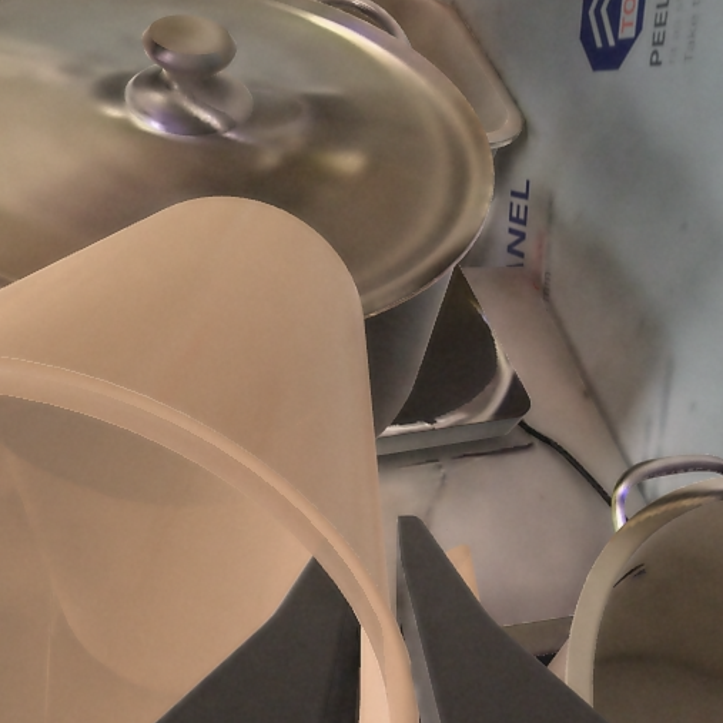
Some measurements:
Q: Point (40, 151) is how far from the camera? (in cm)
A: 31.2 cm.
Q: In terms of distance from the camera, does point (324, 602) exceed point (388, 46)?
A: No.
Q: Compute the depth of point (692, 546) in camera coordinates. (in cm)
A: 47.3 cm.
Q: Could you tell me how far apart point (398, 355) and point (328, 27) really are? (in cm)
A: 19.7 cm.
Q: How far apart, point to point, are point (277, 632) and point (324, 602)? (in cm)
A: 0.8 cm.
